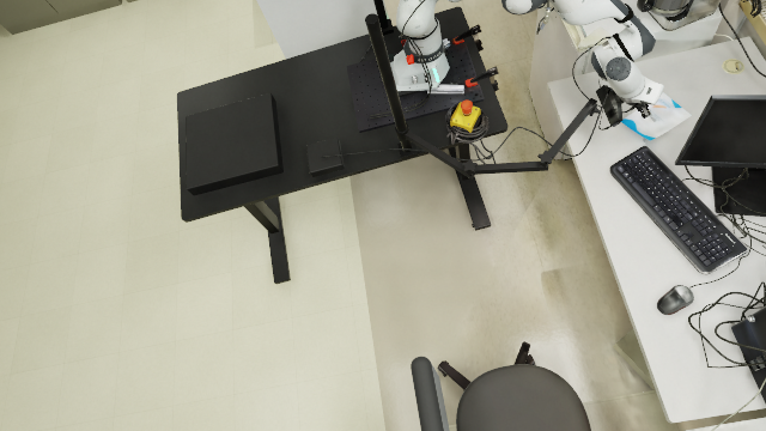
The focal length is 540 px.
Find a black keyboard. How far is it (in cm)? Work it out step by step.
Location: (713, 253)
Edge pixels: (659, 229), (694, 194)
Size in pixels = √((694 − 659)² + (229 − 194)²) = 49 px
Real size ≈ 16.7 cm
Distance from the camera = focal length × real size ÷ size in pixels = 540 × 16.7 ÷ 49 = 184.0 cm
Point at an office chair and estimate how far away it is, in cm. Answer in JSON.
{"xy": [521, 407], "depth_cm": 180.6}
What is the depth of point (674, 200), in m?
1.775
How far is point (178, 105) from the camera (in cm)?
217.5
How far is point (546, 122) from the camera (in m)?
2.670
